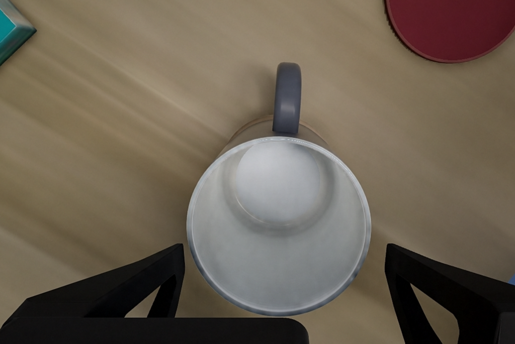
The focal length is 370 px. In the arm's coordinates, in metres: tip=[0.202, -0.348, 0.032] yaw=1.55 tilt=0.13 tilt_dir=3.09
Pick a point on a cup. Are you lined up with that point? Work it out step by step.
Cup: at (262, 188)
Spot straight below the gripper: (281, 199)
Gap right in the image ≈ -0.013 m
Gap up in the image ≈ 0.007 m
Image right, in the arm's axes = (cos(yaw), sin(yaw)) = (cos(1.55), sin(1.55)) = (0.021, 1.000)
Image up, in the arm's axes = (-sin(yaw), cos(yaw)) = (-1.000, 0.021)
Move = gap right · image right + gap up · image up = -0.013 · (0.021, 1.000) + 0.007 · (-1.000, 0.021) = (-0.007, -0.013) m
Goal = tip + move = (0.202, -0.348) + (-0.007, -0.013) = (0.195, -0.361) m
Distance to move = √((-0.007)² + (-0.013)²) = 0.015 m
Lined up (within 0.02 m)? 0.015 < 0.02, so yes
